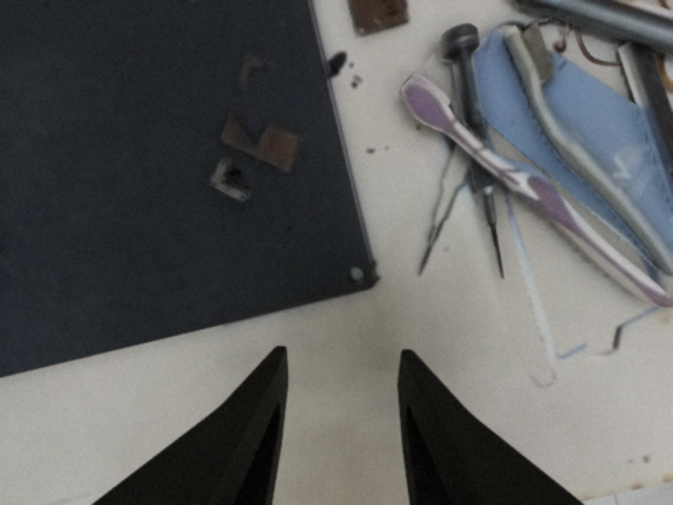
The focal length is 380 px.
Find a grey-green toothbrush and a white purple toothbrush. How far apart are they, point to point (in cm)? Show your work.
Grey-green toothbrush: at (519, 44), depth ~ 18.8 cm
White purple toothbrush: at (576, 228), depth ~ 19.2 cm
Gap in the image plane ~ 9.6 cm
Depth gap = 19.2 - 18.8 = 0.4 cm
Straight-line distance = sqrt(gap in the image plane**2 + depth gap**2) = sqrt(9.6**2 + 0.4**2) = 9.6 cm
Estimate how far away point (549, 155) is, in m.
0.202
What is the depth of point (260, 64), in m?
0.192
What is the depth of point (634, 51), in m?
0.194
